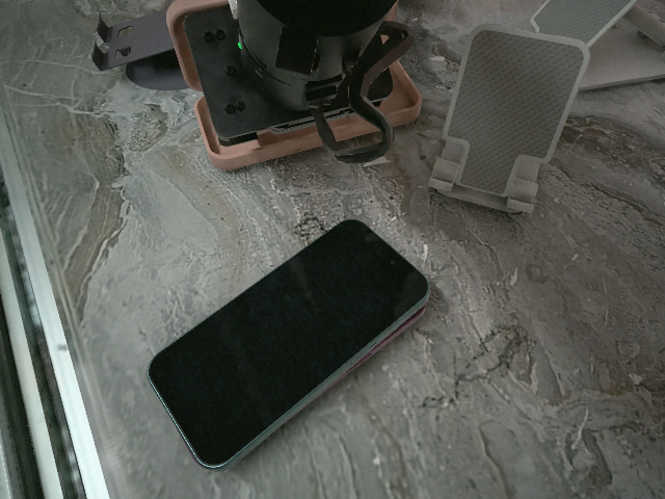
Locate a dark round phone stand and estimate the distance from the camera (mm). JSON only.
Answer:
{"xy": [152, 59], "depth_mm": 419}

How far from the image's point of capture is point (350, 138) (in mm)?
358

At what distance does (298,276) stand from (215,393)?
0.249 feet

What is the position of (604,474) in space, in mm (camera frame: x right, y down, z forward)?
(129, 107, 226)

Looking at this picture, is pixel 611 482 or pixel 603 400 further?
pixel 603 400

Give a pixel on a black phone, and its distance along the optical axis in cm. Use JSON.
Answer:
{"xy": [306, 339], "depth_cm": 24.7}

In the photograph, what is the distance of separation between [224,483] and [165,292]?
11.6cm

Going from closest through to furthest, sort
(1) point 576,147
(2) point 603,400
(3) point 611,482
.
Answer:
(3) point 611,482, (2) point 603,400, (1) point 576,147

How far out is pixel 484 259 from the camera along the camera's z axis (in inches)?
11.61

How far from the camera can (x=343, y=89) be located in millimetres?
264

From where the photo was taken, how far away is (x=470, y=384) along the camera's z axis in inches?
9.93

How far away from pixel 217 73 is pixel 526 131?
0.586ft

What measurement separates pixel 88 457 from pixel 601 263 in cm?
31.3

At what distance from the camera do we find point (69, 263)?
0.996ft

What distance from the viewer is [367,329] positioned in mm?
247

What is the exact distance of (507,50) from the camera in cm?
26.4

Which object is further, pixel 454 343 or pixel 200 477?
pixel 454 343

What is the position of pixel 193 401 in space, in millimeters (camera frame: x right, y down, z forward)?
(-68, 75, 234)

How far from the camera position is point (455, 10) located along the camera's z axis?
17.66 inches
